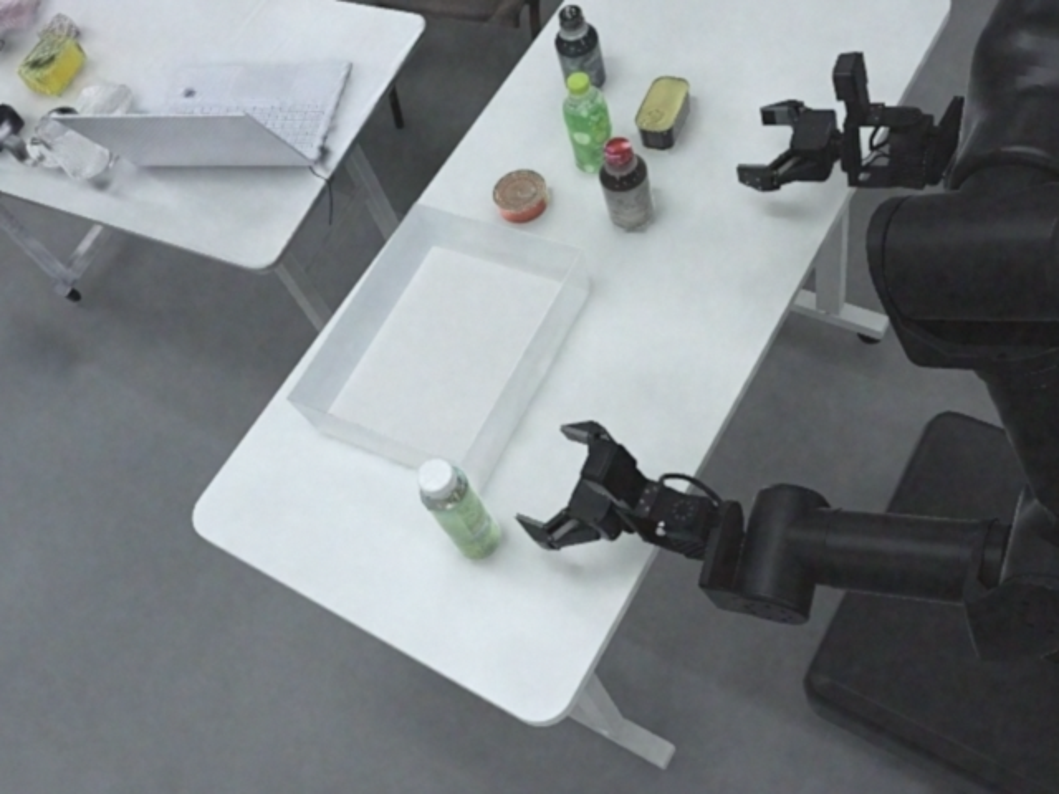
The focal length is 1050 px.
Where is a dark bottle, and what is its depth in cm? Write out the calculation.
Location: (627, 202)
Edges: (604, 197), (651, 185)
Apparent size = √((651 - 604)² + (197 - 185)²) = 49 px
Actual size ≈ 6.5 cm
Distance = focal length · actual size / apparent size = 1050 · 6.5 / 49 = 139.3 cm
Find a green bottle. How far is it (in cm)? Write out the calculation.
Location: (584, 128)
Edges: (568, 135), (612, 125)
Apparent size = √((612 - 568)² + (135 - 125)²) = 45 px
Actual size ≈ 6.2 cm
Distance = focal length · actual size / apparent size = 1050 · 6.2 / 45 = 144.7 cm
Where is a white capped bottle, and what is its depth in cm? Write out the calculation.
Location: (465, 531)
Edges: (443, 531), (482, 502)
Apparent size = √((482 - 443)² + (531 - 502)²) = 49 px
Actual size ≈ 5.5 cm
Distance = focal length · actual size / apparent size = 1050 · 5.5 / 49 = 117.9 cm
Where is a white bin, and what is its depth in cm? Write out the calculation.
Location: (417, 369)
Edges: (379, 454), (503, 226)
Apparent size = √((503 - 379)² + (454 - 226)²) = 260 px
Actual size ≈ 34.7 cm
Distance = focal length · actual size / apparent size = 1050 · 34.7 / 260 = 140.1 cm
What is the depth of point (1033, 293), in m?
0.64
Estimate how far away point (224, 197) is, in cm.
182.2
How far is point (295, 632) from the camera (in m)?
2.13
